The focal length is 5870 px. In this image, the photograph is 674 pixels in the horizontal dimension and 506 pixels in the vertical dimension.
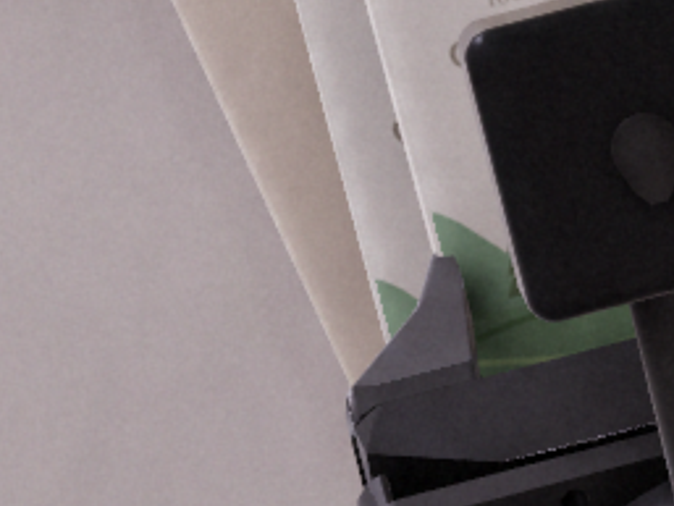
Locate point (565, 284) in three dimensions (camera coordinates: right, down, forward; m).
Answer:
(0.031, 0.004, 0.806)

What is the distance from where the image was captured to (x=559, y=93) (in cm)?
80.3

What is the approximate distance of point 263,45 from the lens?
1.054 metres

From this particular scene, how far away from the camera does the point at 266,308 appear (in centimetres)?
133.5

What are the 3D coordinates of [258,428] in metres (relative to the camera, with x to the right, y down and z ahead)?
(-0.018, 0.040, 1.330)

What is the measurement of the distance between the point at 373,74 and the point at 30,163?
0.351 metres

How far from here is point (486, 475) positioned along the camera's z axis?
861 millimetres

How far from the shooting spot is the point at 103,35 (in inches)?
53.06

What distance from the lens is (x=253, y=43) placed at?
1.054m

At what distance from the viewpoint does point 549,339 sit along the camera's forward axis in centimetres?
93.4

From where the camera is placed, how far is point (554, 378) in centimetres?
86.6

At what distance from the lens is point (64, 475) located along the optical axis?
4.366 feet

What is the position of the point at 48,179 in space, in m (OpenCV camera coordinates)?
(-0.066, -0.017, 1.343)
